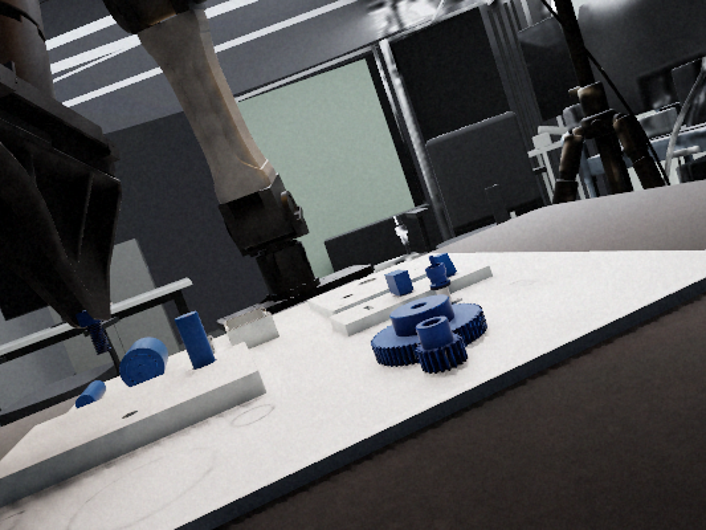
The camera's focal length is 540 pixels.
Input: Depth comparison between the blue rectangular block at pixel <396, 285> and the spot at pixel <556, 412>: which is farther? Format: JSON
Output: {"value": "blue rectangular block at pixel <396, 285>"}
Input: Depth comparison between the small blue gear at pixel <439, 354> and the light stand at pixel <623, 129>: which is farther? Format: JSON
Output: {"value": "light stand"}
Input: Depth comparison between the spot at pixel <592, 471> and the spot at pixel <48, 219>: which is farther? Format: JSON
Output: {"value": "spot at pixel <48, 219>"}
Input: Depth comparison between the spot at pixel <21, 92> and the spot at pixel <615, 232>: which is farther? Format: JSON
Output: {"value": "spot at pixel <615, 232>"}
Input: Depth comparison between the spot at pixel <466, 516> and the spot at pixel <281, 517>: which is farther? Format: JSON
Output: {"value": "spot at pixel <281, 517>"}
